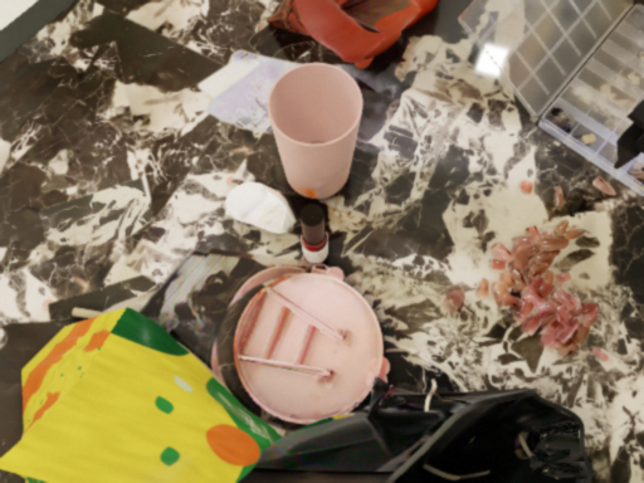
Can you tell how far the pink cup at (333, 108) is from the camera? Roughly is fine. Answer in a sentence.
In this image, the depth of the pink cup at (333, 108) is roughly 19in.
Can you tell how far the small bottle at (310, 239) is from the camera? Roughly is fine. Answer in a sentence.
In this image, the depth of the small bottle at (310, 239) is roughly 18in.
Can you tell how far the white rounded block at (274, 206) is from the camera? Roughly is fine. Answer in a sentence.
In this image, the depth of the white rounded block at (274, 206) is roughly 20in.
Can you tell how far the pink round case at (298, 367) is from the camera? Roughly is fine. Answer in a sentence.
In this image, the depth of the pink round case at (298, 367) is roughly 19in.
Can you tell how far the spot at (177, 408) is from the camera? Roughly is fine. Answer in a sentence.
In this image, the depth of the spot at (177, 408) is roughly 17in.
